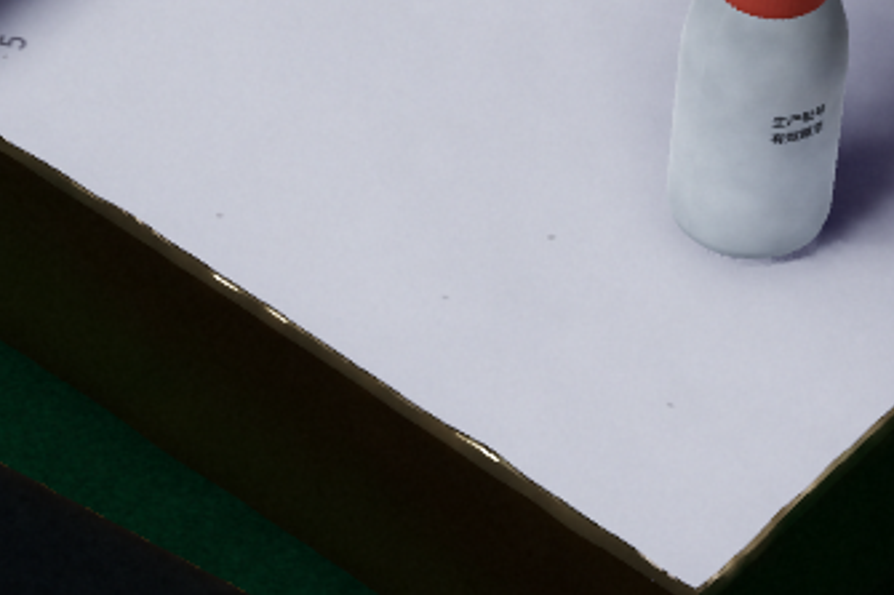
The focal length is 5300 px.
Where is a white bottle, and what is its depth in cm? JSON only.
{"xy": [767, 84], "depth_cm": 83.8}
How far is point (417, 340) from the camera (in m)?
0.842
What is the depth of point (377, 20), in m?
0.900
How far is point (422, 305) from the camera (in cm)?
84.9
